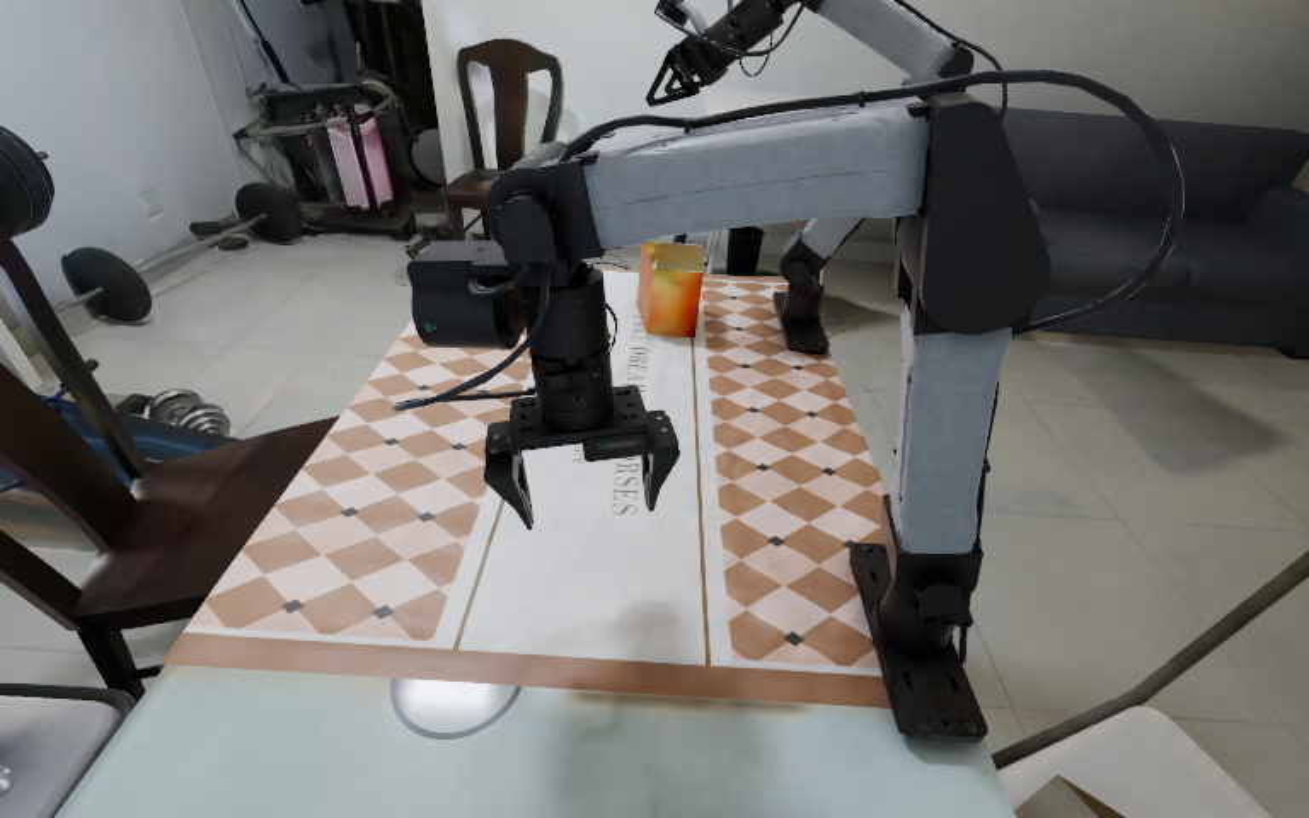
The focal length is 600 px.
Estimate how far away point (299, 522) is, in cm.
64.0
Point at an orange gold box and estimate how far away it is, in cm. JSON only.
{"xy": [674, 287], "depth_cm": 96.8}
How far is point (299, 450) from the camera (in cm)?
120.0
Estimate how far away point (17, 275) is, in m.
0.937
